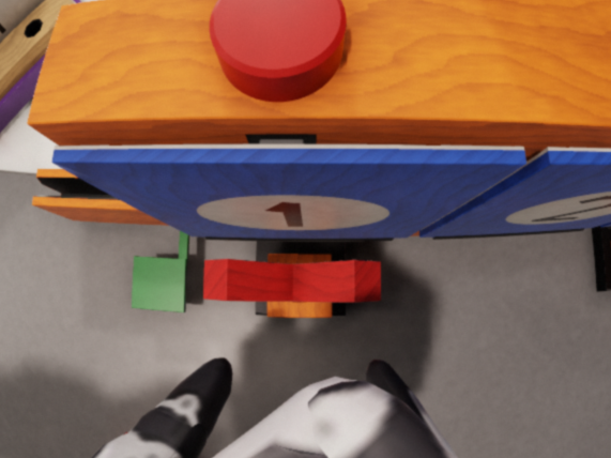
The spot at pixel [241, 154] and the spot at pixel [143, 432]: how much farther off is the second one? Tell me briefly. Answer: Something like 2.2 cm.
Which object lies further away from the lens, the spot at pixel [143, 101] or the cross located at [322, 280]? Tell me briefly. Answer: The cross located at [322, 280] is farther.
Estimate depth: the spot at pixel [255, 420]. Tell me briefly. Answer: Roughly 22.4 cm.
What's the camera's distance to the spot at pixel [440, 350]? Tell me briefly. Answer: It's about 22.9 cm away.
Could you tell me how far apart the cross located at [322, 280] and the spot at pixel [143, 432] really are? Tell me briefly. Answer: Around 6.9 cm.
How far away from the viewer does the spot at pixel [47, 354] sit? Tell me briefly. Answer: About 23.0 cm from the camera.
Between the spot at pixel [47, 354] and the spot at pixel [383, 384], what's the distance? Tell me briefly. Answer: Best guess: 22.1 cm.
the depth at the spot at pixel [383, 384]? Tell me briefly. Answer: 12.0 cm or so.
